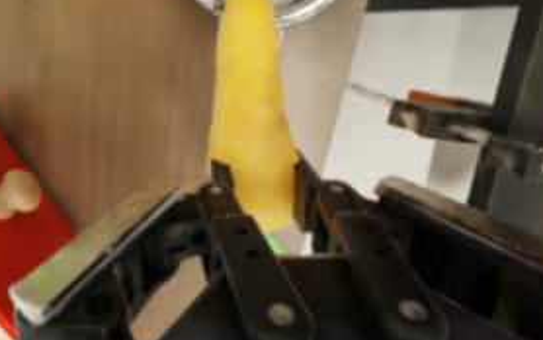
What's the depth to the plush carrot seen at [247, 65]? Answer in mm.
roughly 136 millimeters
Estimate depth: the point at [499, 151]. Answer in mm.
roughly 246 millimeters
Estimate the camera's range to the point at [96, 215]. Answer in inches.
roughly 9.3 inches
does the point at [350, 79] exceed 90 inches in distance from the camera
no
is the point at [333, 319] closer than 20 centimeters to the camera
yes
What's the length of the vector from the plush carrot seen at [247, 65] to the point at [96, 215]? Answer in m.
roughly 0.168 meters
